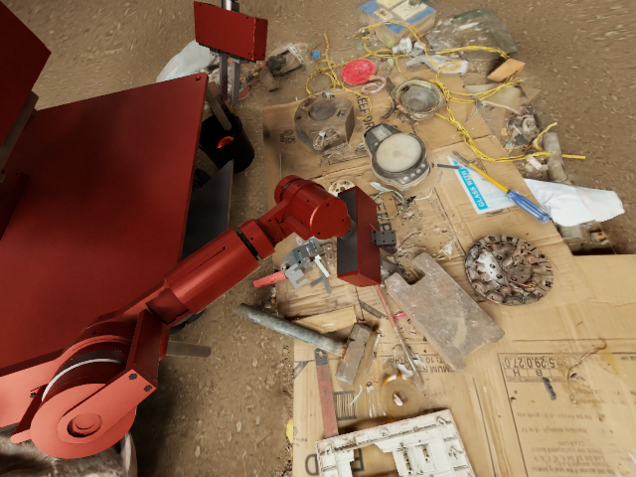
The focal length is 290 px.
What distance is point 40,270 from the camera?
462mm

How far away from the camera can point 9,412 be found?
239 millimetres

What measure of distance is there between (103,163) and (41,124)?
0.836ft

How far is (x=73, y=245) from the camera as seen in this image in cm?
47.1

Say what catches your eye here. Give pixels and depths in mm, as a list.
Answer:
- round loudspeaker [406, 94]: 763 mm
- white plastic plate [411, 446]: 480 mm
- motor housing [321, 127]: 729 mm
- hammer [357, 345]: 540 mm
- round metal disc [504, 257]: 555 mm
- faded red flat bar [324, 384]: 554 mm

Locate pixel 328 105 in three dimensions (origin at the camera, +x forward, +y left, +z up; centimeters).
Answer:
(77.6, -2.8, 35.9)

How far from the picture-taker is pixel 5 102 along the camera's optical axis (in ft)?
1.19

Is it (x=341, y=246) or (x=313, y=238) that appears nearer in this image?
(x=341, y=246)

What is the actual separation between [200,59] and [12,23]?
26.34 inches

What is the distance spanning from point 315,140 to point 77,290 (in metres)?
0.56

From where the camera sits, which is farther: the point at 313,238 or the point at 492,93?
the point at 492,93

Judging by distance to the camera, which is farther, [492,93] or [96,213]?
[492,93]

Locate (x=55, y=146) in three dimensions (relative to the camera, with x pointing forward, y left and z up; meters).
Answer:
(0.594, 0.544, 0.190)

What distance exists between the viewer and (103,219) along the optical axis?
48.3 cm

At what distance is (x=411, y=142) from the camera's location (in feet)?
2.16

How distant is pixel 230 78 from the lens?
977 millimetres

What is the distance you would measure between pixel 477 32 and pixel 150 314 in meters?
1.10

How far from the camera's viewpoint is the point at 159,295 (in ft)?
1.03
